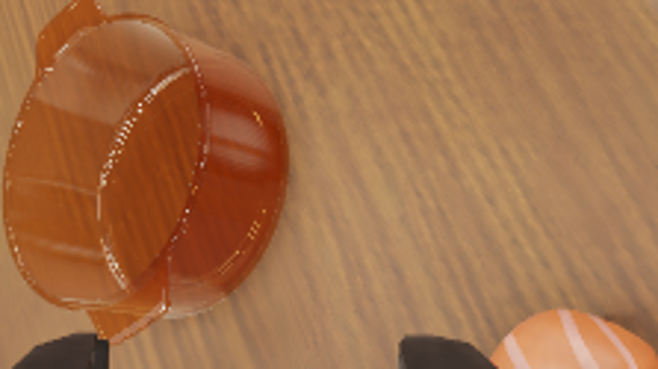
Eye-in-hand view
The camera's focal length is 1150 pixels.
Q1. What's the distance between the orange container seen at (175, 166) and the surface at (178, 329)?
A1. Roughly 4.9 cm.

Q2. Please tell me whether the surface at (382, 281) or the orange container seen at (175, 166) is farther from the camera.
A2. The orange container seen at (175, 166).

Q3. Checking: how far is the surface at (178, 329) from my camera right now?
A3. Roughly 33.8 cm.

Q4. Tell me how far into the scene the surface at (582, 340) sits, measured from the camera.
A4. Roughly 23.5 cm.

